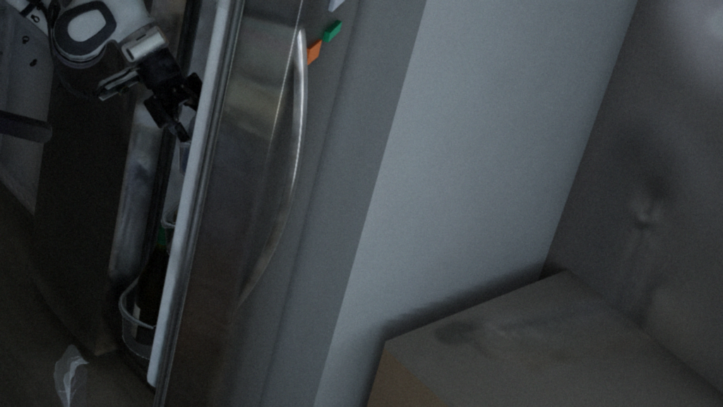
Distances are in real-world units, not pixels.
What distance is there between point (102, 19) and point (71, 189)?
1181mm

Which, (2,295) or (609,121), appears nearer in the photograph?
(609,121)

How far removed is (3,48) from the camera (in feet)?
13.94

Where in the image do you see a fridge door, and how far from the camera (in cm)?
(222, 265), 284.4 cm

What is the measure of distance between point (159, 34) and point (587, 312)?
4.274ft

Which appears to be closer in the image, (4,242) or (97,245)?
(97,245)

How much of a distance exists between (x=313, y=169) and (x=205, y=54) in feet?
2.06

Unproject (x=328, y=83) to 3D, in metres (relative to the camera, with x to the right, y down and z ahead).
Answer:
(-0.062, -0.228, 2.905)

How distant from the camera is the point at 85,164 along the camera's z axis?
148.93 inches

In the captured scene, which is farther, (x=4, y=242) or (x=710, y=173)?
(x=4, y=242)

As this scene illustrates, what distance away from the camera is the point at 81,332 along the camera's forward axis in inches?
156.54

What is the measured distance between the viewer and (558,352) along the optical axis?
336.6 cm

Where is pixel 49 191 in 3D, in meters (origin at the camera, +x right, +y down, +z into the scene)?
(-0.816, -0.030, 3.988)

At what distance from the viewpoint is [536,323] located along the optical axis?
3.44 metres

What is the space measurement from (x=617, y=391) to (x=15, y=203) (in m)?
2.04

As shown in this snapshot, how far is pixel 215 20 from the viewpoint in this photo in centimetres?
265.3

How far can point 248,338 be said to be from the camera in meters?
3.06

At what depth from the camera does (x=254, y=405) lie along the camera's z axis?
3384mm

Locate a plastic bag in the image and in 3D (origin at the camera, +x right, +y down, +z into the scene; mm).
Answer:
[72,368], at (-510, 291, 2693)
